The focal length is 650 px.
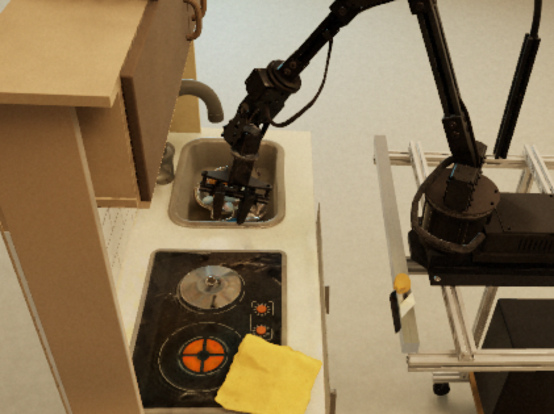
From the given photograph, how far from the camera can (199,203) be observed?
1.122 metres

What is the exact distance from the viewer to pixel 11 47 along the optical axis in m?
0.518

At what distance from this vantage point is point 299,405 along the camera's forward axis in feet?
2.511

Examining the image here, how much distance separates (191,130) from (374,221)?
3.285 feet

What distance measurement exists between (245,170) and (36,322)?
0.375 metres

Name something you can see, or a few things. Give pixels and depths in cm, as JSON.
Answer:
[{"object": "yellow cloth", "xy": [255, 388], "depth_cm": 77.7}, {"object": "cupboard door", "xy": [149, 93], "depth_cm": 55.2}, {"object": "silver metal pot lid", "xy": [212, 288], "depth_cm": 90.8}]

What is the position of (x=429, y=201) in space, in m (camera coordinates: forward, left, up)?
(0.822, -0.196, 0.007)

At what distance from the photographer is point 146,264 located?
0.957 metres

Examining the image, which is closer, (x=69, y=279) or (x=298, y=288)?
(x=69, y=279)

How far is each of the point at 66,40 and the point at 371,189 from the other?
175.3 cm

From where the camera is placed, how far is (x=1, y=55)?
50.8cm

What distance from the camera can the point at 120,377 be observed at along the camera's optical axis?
689mm

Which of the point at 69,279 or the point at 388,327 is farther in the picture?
the point at 388,327

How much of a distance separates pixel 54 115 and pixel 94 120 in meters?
0.028

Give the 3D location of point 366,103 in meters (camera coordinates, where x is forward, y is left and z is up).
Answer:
(2.664, -0.368, 0.423)

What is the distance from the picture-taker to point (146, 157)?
0.543 metres

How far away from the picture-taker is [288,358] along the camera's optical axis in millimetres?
811
